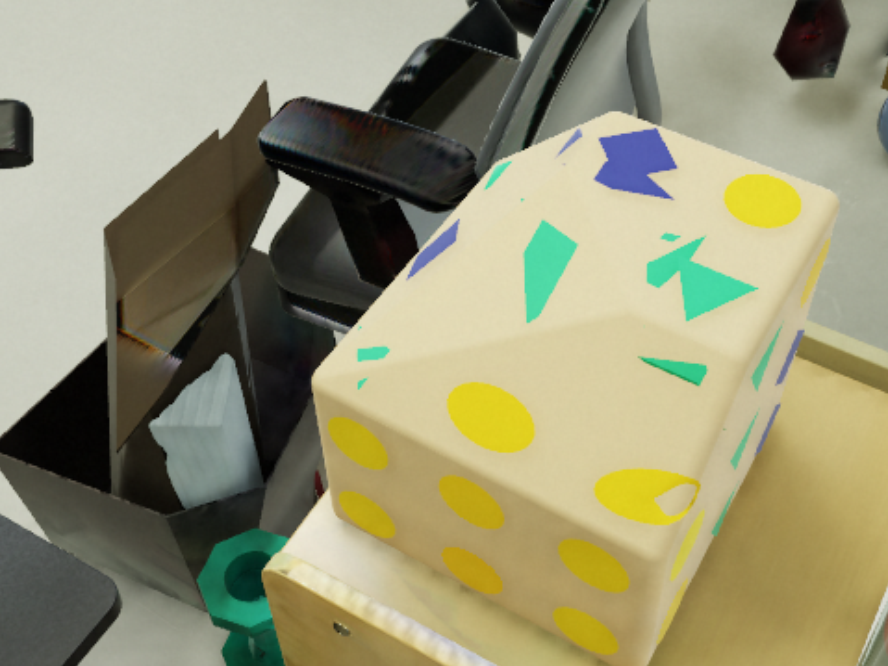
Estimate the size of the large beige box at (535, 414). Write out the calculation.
True size ~ 24.0 cm
Edges: (449, 578), (683, 135)
Size in the image = sqrt((683 - 449)**2 + (578 - 135)**2) = 501 px
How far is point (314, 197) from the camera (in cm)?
150.0
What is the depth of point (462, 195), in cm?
118.0
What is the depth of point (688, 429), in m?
0.50
